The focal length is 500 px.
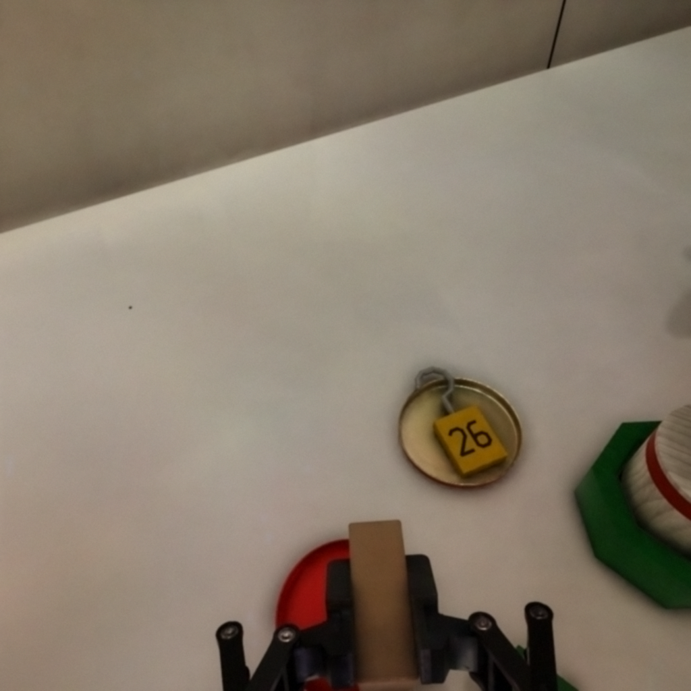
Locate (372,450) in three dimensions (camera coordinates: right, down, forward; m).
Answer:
(0.015, 0.057, 0.269)

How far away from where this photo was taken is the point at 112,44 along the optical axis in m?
0.369

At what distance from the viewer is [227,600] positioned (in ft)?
0.738

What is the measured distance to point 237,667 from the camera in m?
0.126

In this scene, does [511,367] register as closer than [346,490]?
No

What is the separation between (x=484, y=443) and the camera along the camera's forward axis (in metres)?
0.258

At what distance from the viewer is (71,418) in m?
0.293

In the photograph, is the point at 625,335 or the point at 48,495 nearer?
the point at 48,495

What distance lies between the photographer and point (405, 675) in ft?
0.450

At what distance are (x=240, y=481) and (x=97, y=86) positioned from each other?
32.8cm

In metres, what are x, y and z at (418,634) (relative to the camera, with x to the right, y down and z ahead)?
(0.020, 0.079, 0.135)

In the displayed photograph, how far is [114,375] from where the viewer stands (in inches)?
12.27

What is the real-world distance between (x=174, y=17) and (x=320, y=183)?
0.163m

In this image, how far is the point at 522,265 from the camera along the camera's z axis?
1.169ft

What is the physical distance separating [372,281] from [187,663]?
0.247m

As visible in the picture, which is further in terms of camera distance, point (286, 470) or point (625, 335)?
point (625, 335)

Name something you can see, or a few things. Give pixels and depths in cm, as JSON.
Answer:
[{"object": "yellow tag", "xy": [469, 442], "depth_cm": 25.8}]

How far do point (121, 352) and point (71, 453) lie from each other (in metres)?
0.073
